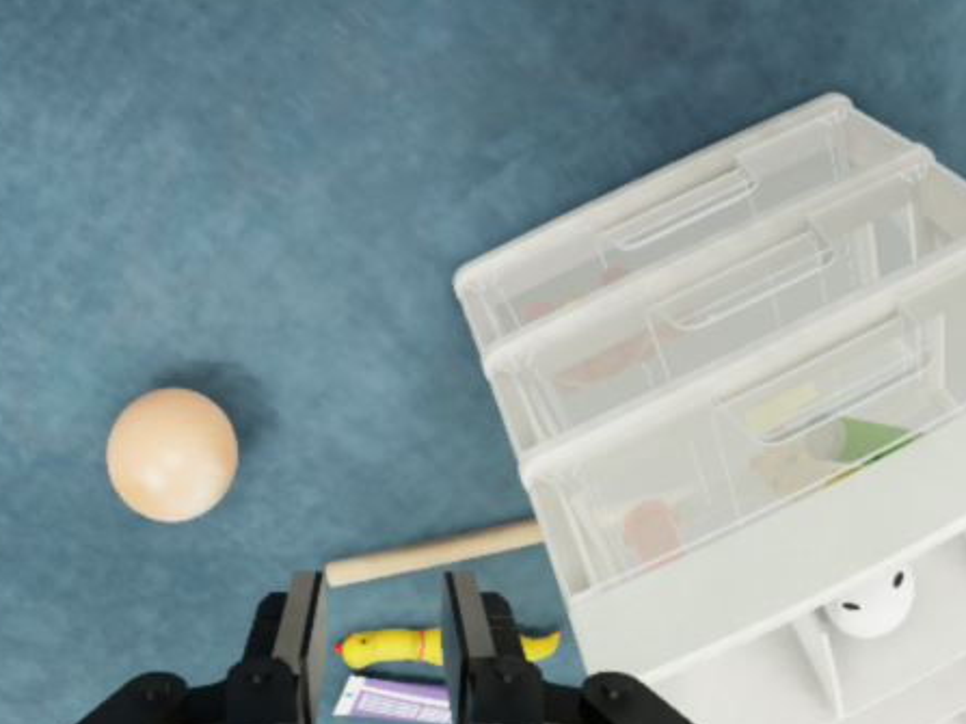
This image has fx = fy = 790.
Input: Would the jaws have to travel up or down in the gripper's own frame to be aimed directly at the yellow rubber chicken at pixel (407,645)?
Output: Down.
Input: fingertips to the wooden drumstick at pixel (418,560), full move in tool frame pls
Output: Right: 2.1 cm, down: 12.2 cm, forward: 26.3 cm.
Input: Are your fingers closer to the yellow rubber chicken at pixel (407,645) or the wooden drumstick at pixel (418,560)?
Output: The wooden drumstick.
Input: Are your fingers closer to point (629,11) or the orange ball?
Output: The orange ball.
